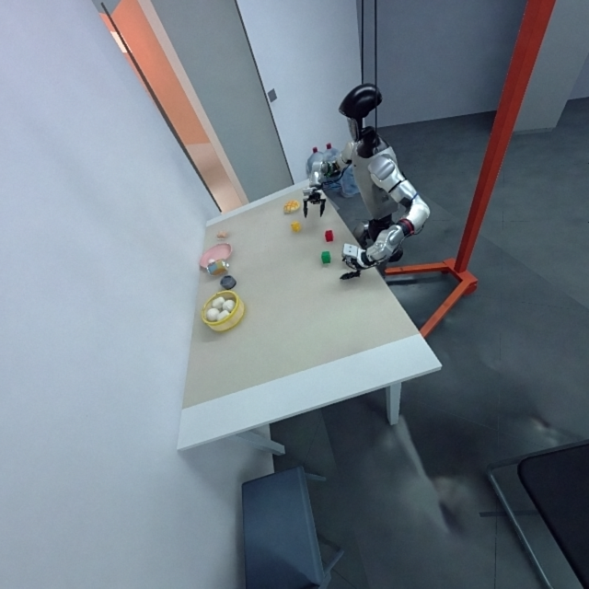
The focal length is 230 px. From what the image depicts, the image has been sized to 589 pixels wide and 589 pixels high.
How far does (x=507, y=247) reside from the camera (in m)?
1.694

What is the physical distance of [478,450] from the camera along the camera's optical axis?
1075 millimetres

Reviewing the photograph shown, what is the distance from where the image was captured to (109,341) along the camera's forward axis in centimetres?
61.3

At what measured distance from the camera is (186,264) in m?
1.150

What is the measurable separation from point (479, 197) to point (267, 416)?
1379 mm

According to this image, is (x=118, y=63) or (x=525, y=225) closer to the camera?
(x=118, y=63)

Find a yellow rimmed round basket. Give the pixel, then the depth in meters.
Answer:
(226,326), 0.909 meters

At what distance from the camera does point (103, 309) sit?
631mm

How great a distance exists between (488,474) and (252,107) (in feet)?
9.660

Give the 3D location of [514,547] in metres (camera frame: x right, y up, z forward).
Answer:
(0.835, -0.957, 0.880)

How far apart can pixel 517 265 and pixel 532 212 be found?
0.615 metres

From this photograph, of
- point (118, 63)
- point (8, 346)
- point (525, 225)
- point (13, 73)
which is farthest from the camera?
point (525, 225)

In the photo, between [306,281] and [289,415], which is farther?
[306,281]

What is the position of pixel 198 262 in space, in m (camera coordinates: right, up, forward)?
(-0.531, 0.175, 1.284)

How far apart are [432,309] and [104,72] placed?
2170mm

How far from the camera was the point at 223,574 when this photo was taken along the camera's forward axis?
0.700 m

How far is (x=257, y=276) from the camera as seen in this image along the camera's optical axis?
3.562ft

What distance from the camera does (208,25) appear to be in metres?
1.647
